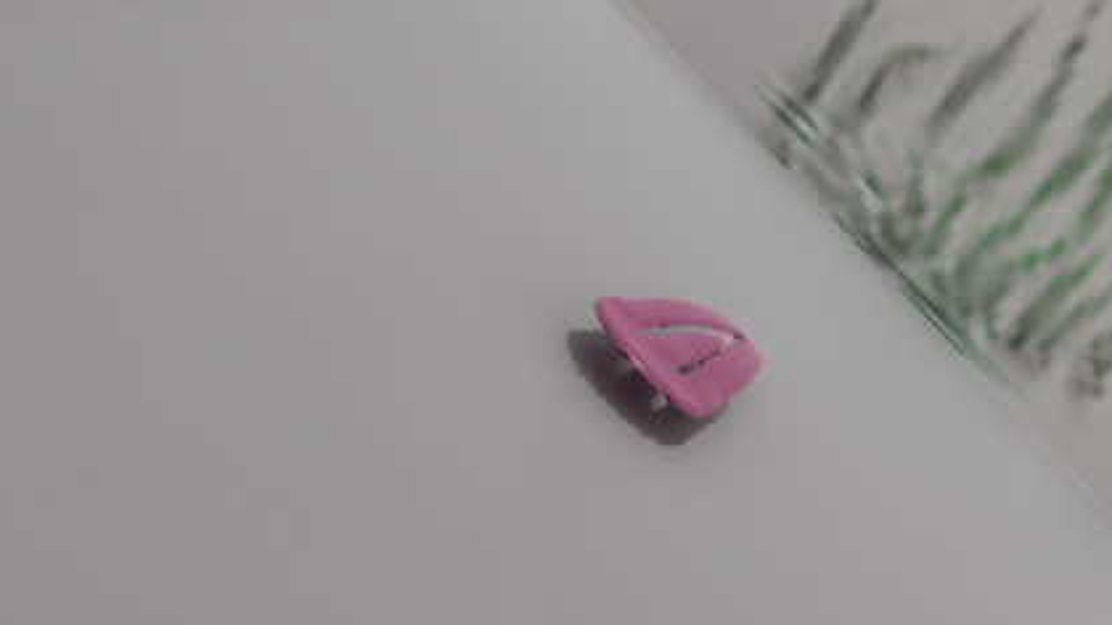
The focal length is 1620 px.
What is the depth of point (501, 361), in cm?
11.8
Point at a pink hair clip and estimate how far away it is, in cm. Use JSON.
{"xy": [745, 364], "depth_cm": 15.1}
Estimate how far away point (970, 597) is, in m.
0.174
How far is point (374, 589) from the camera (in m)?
0.081
